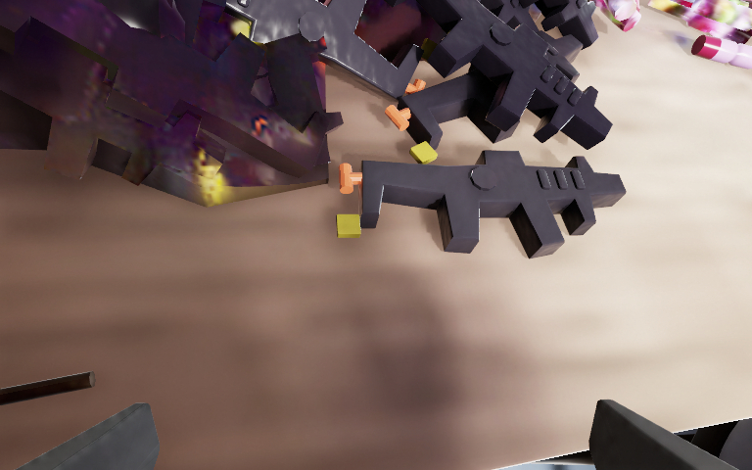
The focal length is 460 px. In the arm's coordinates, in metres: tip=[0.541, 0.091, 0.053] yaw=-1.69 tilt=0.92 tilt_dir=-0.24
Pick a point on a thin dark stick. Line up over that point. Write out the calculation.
Thin dark stick: pixel (76, 380)
Going straight down, the gripper lands at: (357, 438)
Gap right in the image ≈ -0.076 m
Gap up in the image ≈ 0.013 m
Image right, in the arm's axes = (cos(yaw), sin(yaw)) = (cos(-1.69), sin(-1.69)) = (-0.119, -0.993)
Image up, in the arm's axes = (-sin(yaw), cos(yaw)) = (0.993, -0.119)
Move = gap right × image right + gap up × image up = -0.076 × (-0.119, -0.993) + 0.013 × (0.993, -0.119) = (0.022, 0.074) m
Goal = tip + move = (0.541, 0.091) + (0.022, 0.074) = (0.563, 0.165) m
Distance to move = √(0.022² + 0.074²) = 0.077 m
Already lined up (within 0.02 m)? 0.077 ≥ 0.02, so no
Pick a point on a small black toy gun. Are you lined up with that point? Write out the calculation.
Small black toy gun: pixel (540, 187)
Going straight down, the gripper lands at: (357, 438)
Gap right in the image ≈ 0.064 m
Gap up in the image ≈ 0.085 m
Image right, in the arm's axes = (cos(yaw), sin(yaw)) = (cos(-1.69), sin(-1.69)) = (-0.119, -0.993)
Image up, in the arm's axes = (-sin(yaw), cos(yaw)) = (0.993, -0.119)
Move = gap right × image right + gap up × image up = 0.064 × (-0.119, -0.993) + 0.085 × (0.993, -0.119) = (0.077, -0.074) m
Goal = tip + move = (0.541, 0.091) + (0.077, -0.074) = (0.618, 0.017) m
Distance to move = √(0.077² + (-0.074)²) = 0.107 m
Lined up (within 0.02 m)? 0.107 ≥ 0.02, so no
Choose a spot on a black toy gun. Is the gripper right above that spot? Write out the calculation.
Black toy gun: pixel (472, 34)
Going straight down, the gripper lands at: (357, 438)
Gap right in the image ≈ 0.037 m
Gap up in the image ≈ 0.138 m
Image right, in the arm's axes = (cos(yaw), sin(yaw)) = (cos(-1.69), sin(-1.69)) = (-0.119, -0.993)
Image up, in the arm's axes = (-sin(yaw), cos(yaw)) = (0.993, -0.119)
Move = gap right × image right + gap up × image up = 0.037 × (-0.119, -0.993) + 0.138 × (0.993, -0.119) = (0.133, -0.053) m
Goal = tip + move = (0.541, 0.091) + (0.133, -0.053) = (0.674, 0.038) m
Distance to move = √(0.133² + (-0.053)²) = 0.143 m
Lined up (within 0.02 m)? 0.143 ≥ 0.02, so no
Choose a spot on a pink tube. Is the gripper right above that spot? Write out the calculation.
Pink tube: pixel (726, 55)
Going straight down, the gripper lands at: (357, 438)
Gap right in the image ≈ 0.191 m
Gap up in the image ≈ 0.188 m
Image right, in the arm's axes = (cos(yaw), sin(yaw)) = (cos(-1.69), sin(-1.69)) = (-0.119, -0.993)
Image up, in the arm's axes = (-sin(yaw), cos(yaw)) = (0.993, -0.119)
Move = gap right × image right + gap up × image up = 0.191 × (-0.119, -0.993) + 0.188 × (0.993, -0.119) = (0.164, -0.212) m
Goal = tip + move = (0.541, 0.091) + (0.164, -0.212) = (0.705, -0.121) m
Distance to move = √(0.164² + (-0.212)²) = 0.268 m
Lined up (within 0.02 m)? 0.268 ≥ 0.02, so no
